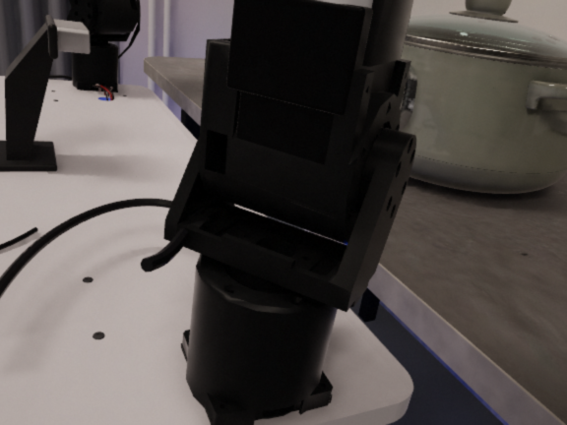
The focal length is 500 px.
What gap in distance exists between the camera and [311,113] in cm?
16.6

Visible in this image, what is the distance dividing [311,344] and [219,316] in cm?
3.8

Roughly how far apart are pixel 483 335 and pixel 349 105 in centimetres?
19.5

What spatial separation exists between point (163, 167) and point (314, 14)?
1.073 feet

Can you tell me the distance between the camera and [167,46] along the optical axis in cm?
167.6

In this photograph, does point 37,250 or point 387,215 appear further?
point 37,250

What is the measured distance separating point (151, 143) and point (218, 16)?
1.35 metres

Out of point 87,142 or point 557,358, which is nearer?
point 557,358

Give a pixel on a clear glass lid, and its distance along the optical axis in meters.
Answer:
(465, 29), 0.463 meters

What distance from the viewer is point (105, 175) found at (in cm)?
41.9

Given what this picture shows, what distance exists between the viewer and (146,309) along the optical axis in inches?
10.29

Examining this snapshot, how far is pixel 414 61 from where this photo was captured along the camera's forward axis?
0.46 metres

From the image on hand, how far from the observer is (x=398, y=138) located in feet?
0.60

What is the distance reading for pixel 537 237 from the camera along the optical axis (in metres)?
0.43

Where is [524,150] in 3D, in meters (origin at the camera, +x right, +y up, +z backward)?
(0.220, 0.057, -0.461)

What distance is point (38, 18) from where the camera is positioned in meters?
1.53

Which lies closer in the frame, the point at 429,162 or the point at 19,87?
the point at 19,87

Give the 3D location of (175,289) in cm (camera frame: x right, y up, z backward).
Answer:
(-6.1, -4.4, -28.2)
